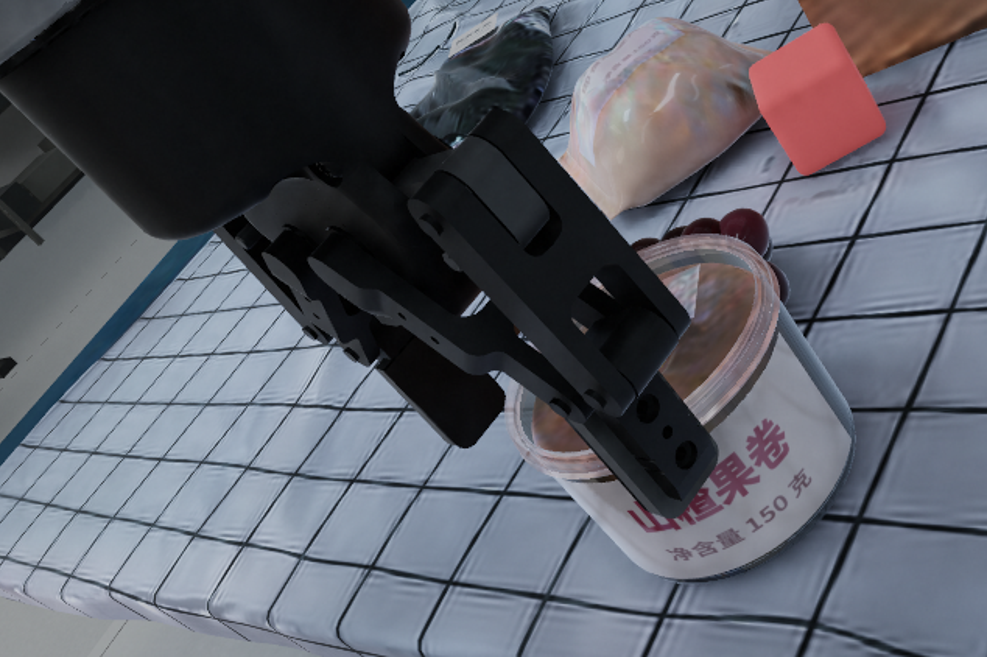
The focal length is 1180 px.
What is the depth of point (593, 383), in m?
0.22
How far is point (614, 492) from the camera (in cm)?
30.2
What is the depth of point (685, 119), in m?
0.47
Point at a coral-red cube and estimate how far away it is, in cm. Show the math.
Pixel: (827, 128)
Edge pixels: (784, 46), (846, 155)
Size in pixels = sqrt((846 - 784)**2 + (155 - 46)**2) = 125 px
True size ~ 4.8 cm
Distance from the camera = focal length * true size / size in pixels = 1180 * 4.8 / 125 = 45.3 cm
